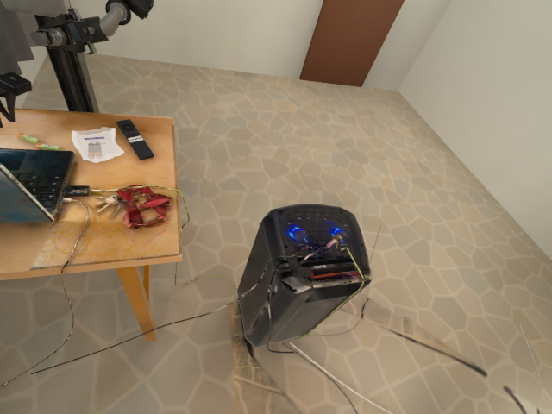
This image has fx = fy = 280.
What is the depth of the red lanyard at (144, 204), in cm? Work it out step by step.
Real size ≈ 10.4 cm
Edge pixels: (125, 209), (170, 199)
Size in the image = √((170 - 125)² + (209 - 199)²) = 46 px
Depth = focal length · real size / size in the image = 280 · 10.4 / 46 = 63.3 cm
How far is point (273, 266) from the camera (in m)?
0.80
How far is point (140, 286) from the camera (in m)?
0.78
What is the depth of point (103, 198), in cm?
65.4
